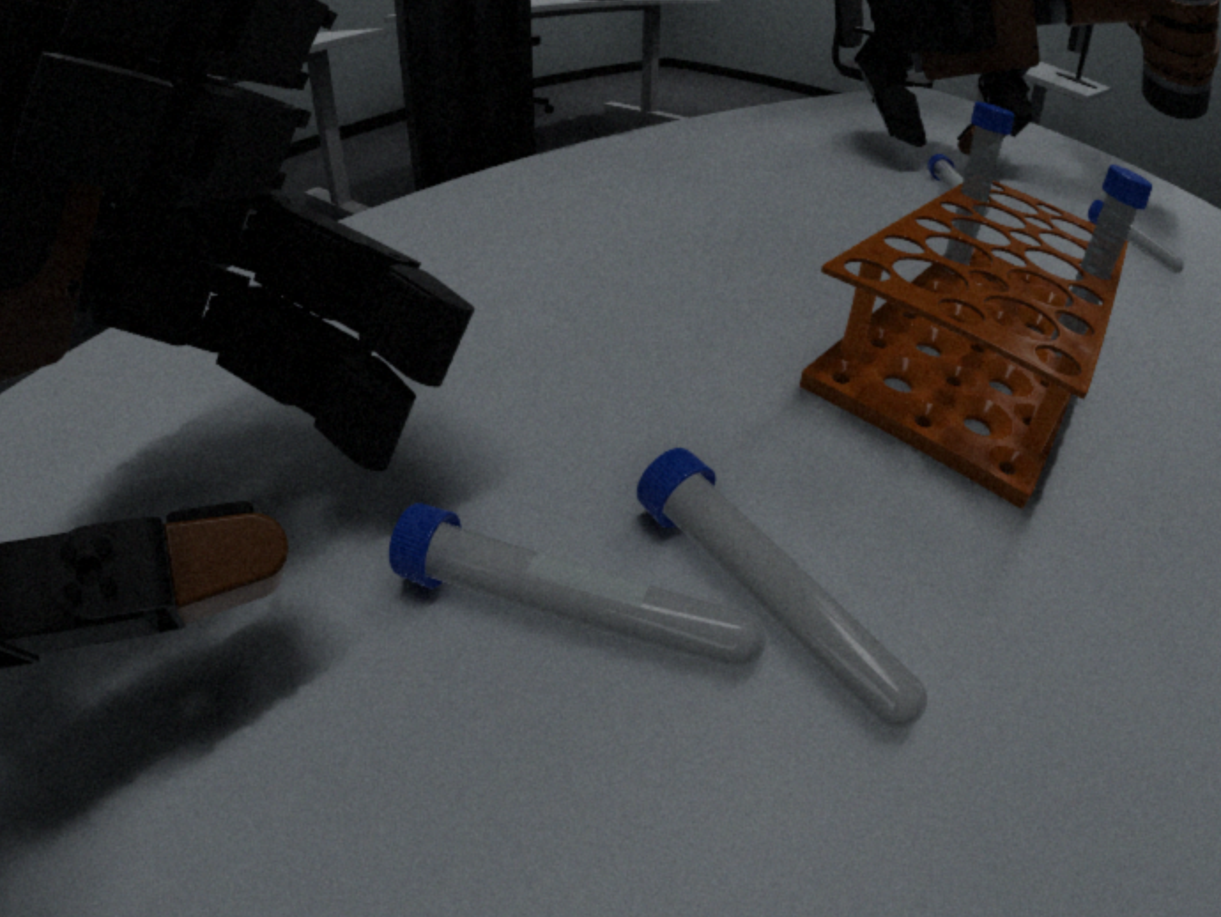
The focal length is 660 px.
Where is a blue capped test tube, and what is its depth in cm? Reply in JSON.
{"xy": [620, 616], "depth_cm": 15.7}
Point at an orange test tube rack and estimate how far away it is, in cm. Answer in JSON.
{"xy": [1016, 425], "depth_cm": 22.4}
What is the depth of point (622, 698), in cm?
15.5
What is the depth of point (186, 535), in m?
0.120
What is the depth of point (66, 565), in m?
0.098
